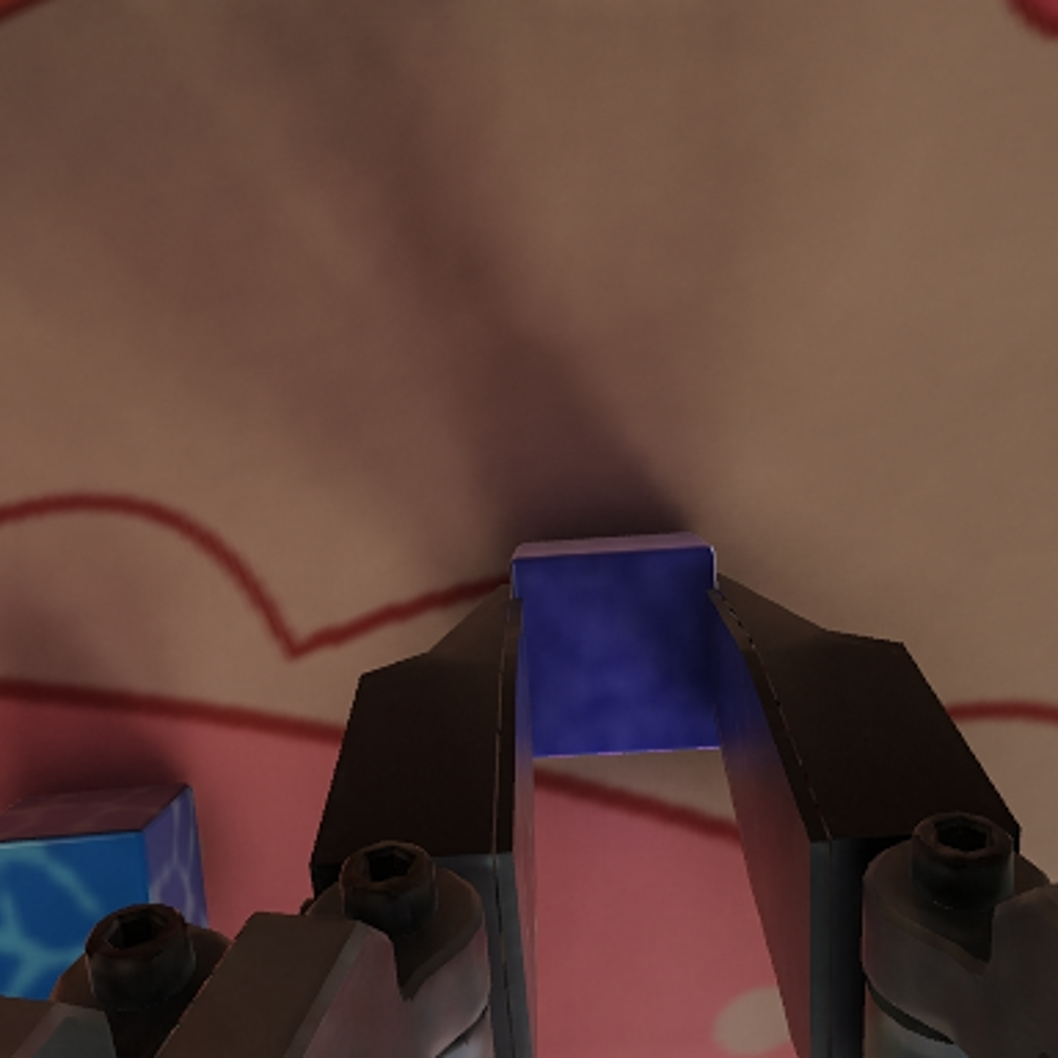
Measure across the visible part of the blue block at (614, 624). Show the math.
True size ≈ 2.2 cm
Edge pixels: (610, 537), (622, 752)
Apparent size = √((622 - 610)² + (752 - 537)²) = 215 px
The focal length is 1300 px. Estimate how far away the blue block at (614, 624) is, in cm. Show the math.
Depth = focal length · true size / apparent size = 1300 · 2.2 / 215 = 13.3 cm
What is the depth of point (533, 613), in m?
0.126
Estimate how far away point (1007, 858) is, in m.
0.067
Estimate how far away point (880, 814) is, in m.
0.079
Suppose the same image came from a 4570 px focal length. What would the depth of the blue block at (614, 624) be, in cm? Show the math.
Depth = focal length · true size / apparent size = 4570 · 2.2 / 215 = 46.8 cm
